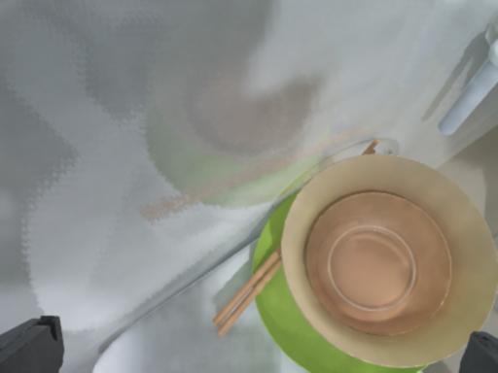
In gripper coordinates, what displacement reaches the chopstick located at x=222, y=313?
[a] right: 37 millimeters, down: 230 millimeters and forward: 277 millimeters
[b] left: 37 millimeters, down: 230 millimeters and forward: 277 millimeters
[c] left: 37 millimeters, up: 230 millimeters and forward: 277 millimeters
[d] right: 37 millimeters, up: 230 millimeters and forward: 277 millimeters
b
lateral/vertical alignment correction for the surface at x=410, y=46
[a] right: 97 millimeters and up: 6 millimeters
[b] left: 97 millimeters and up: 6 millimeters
a
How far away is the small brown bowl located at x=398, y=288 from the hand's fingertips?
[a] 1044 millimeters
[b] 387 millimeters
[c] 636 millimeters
b
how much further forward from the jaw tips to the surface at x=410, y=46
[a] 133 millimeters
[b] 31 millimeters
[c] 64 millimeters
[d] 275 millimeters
d
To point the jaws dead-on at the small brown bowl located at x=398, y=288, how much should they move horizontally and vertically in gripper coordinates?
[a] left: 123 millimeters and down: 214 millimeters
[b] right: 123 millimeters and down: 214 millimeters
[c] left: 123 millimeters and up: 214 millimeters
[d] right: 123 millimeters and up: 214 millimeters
b
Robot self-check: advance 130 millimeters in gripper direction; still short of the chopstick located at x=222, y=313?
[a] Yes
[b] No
a
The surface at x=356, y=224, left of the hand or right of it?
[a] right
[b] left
a
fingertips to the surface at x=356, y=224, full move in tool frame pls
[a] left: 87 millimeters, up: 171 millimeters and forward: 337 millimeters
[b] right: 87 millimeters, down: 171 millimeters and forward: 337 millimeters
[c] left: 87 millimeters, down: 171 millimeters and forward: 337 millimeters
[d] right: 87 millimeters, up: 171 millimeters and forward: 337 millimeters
b
